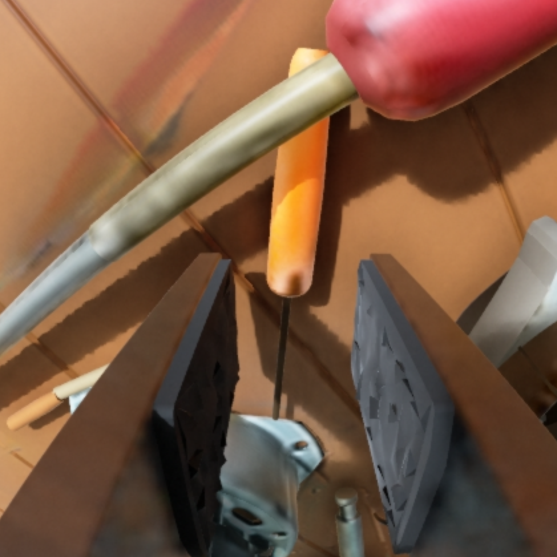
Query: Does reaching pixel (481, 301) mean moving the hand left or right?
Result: right
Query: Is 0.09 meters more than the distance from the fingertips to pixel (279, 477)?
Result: Yes
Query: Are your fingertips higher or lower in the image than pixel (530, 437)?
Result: Higher
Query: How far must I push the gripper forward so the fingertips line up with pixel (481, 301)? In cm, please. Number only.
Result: 0.8
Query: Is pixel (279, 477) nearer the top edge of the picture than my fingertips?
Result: No
